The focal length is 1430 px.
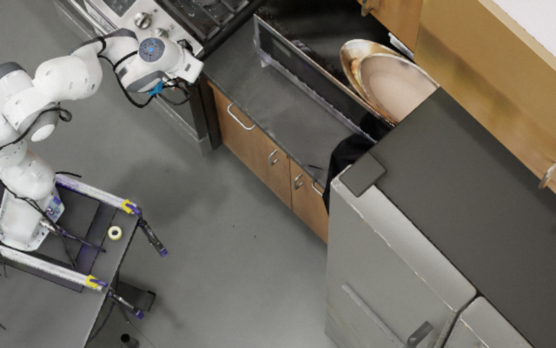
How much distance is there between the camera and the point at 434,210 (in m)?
3.15

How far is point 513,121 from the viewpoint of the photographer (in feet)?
9.50

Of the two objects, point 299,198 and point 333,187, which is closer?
point 333,187

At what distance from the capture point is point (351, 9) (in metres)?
3.95

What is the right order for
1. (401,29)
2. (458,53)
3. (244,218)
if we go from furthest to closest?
(244,218)
(401,29)
(458,53)

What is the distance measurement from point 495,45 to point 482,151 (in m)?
0.54

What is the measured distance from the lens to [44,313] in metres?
4.09

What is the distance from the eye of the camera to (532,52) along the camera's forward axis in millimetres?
2578

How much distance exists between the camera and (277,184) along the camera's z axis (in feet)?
15.60

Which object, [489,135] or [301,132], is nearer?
[489,135]

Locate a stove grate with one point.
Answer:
[234, 11]

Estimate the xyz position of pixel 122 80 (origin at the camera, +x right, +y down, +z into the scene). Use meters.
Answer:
(-0.414, -0.250, 3.826)

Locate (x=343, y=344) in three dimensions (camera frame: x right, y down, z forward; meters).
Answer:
(0.211, 0.547, 4.614)

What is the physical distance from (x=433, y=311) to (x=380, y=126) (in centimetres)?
84.2

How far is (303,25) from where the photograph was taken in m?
3.94

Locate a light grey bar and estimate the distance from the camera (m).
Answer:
(381, 326), 3.782 m

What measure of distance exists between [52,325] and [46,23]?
5.024ft

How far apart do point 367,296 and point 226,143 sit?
1.36m

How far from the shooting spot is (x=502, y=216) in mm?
3143
